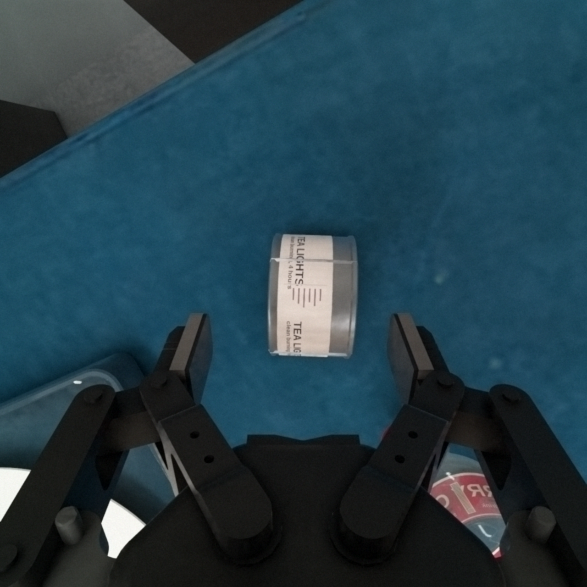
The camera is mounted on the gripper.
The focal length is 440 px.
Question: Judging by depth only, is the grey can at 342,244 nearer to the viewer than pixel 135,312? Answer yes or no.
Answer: yes

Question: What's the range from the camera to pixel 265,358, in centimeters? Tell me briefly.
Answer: From the viewpoint of this photo, pixel 265,358 is 25.5 centimeters away.

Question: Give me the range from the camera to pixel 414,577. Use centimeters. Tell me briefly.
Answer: The distance between the lens and pixel 414,577 is 9.0 centimeters.

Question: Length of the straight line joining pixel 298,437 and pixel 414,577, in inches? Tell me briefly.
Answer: The Euclidean distance from pixel 298,437 to pixel 414,577 measures 7.2 inches.

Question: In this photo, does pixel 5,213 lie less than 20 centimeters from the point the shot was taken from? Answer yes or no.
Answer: no

